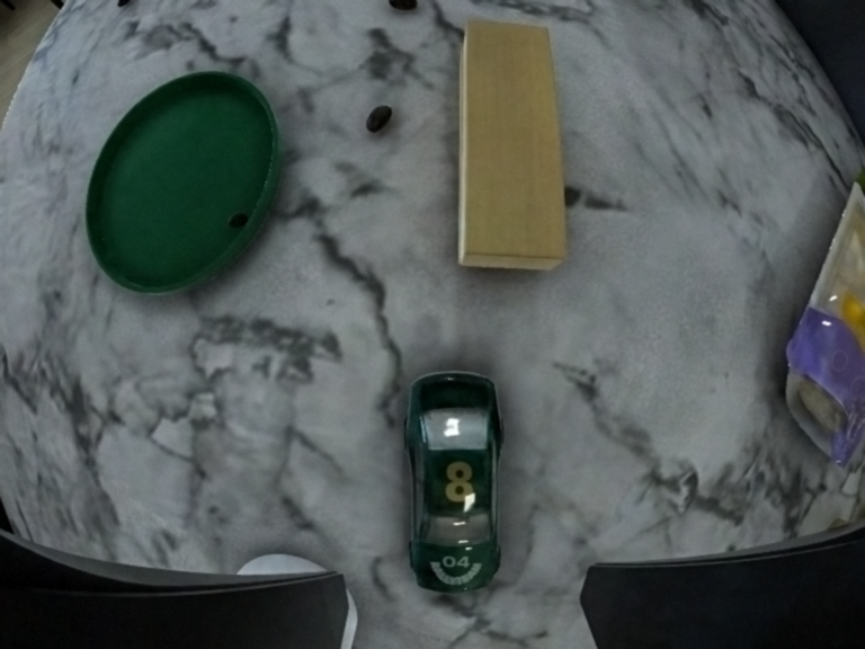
1. how far is the dark green toy car located at [445, 443] off the gripper line vertically in the hand cam
18 millimetres up
2. How far away along the pointing direction is the green lid from the gripper fingertips?
75 millimetres
3. Would moving the gripper 70 millimetres in its pointing direction leave it still before the dark green toy car located at [445, 443]?
no
4. What's the along-axis gap between the gripper tips and the spot at [293, 160]?
76 millimetres
5. To get my fingers lined up with the wooden block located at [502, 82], which way and how far do I move sideways?
12 millimetres to the right
6. Looking at this frame, how far are the fingertips from the spot at [55, 402]?
175 millimetres
